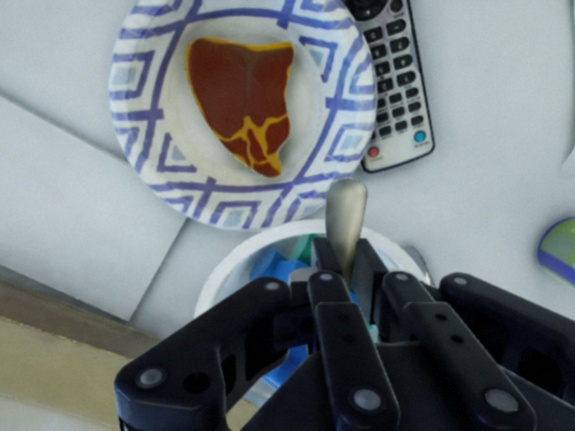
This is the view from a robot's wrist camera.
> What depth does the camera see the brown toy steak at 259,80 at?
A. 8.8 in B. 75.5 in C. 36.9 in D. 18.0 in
A.
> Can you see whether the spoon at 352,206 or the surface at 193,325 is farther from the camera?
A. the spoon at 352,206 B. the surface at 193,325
A.
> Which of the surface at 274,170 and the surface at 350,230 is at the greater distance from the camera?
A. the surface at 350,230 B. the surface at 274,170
B.
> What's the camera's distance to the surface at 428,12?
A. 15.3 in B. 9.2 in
B.
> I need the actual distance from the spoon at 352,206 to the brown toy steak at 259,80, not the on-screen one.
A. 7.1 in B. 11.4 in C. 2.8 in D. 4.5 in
D.
